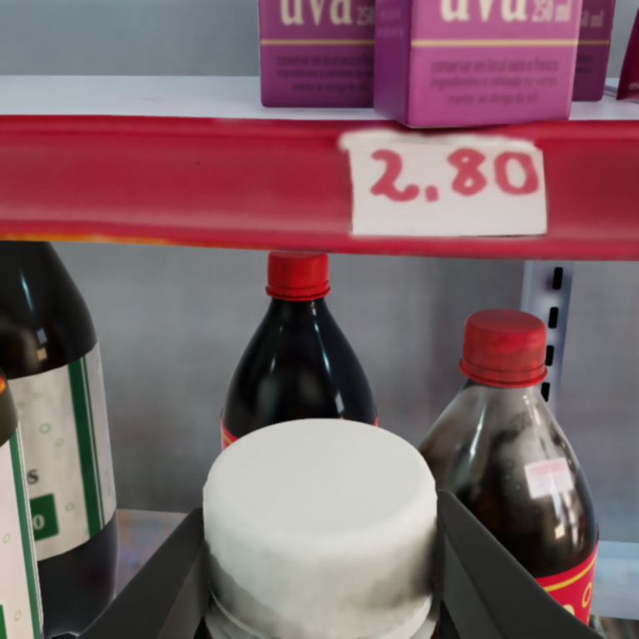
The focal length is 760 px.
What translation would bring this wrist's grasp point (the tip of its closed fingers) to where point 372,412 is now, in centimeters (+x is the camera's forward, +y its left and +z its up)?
(27.6, -2.7, -1.6)

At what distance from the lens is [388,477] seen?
0.314 feet

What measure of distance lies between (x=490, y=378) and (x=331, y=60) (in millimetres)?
125

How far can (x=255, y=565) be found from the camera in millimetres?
87

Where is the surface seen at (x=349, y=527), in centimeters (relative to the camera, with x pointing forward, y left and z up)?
(8.6, -0.3, -2.4)

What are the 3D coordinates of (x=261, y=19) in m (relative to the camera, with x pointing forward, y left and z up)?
(0.247, 0.019, 0.097)

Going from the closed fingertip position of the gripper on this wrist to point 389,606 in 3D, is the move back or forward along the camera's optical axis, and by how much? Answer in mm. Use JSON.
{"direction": "back", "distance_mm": 22}

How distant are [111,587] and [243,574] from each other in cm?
44.1

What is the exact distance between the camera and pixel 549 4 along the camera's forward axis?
0.642ft

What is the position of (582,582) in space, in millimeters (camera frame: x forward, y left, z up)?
(289, -100, -100)

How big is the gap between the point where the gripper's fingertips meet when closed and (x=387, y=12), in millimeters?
153

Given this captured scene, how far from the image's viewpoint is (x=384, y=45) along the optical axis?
0.704 feet

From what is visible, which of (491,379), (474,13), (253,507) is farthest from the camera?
(491,379)

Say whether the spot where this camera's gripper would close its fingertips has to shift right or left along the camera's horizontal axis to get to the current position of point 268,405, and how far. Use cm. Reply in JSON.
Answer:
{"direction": "left", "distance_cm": 2.4}

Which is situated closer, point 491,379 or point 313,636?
point 313,636

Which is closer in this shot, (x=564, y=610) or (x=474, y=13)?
(x=564, y=610)

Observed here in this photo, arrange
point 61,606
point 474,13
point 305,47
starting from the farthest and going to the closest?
point 61,606, point 305,47, point 474,13

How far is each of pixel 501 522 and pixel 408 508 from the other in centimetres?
19.9

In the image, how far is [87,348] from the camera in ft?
1.43

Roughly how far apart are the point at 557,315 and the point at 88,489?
0.31 m

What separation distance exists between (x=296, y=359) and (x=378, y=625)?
0.27 m

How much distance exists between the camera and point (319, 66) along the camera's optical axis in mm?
249

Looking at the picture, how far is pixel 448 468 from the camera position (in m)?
0.29

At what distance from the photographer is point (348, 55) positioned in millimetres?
247

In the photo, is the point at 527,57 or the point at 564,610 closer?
the point at 564,610

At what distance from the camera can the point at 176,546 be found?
94 millimetres

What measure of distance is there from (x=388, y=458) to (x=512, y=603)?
2.9cm
